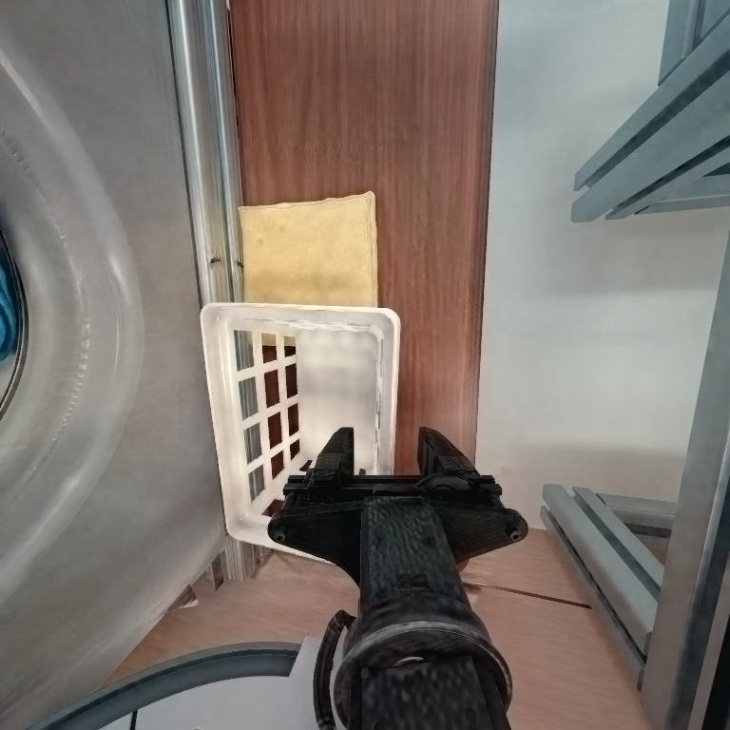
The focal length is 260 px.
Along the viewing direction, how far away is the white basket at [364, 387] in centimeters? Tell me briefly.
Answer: About 18.8 centimetres.
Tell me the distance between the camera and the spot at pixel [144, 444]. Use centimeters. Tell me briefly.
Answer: Close to 14.2 centimetres.
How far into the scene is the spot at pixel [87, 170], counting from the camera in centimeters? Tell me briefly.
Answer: Its depth is about 11.7 centimetres.
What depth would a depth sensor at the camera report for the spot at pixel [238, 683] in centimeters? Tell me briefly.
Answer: About 10.2 centimetres from the camera.
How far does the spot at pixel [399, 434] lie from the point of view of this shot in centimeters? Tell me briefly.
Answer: The camera is 19.6 centimetres from the spot at pixel [399, 434].
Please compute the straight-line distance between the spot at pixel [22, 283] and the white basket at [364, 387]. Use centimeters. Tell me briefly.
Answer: 18.3 centimetres
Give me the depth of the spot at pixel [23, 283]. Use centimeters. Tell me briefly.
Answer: 12.2 centimetres.
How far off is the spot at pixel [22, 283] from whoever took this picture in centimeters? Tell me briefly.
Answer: 12.3 centimetres or so.
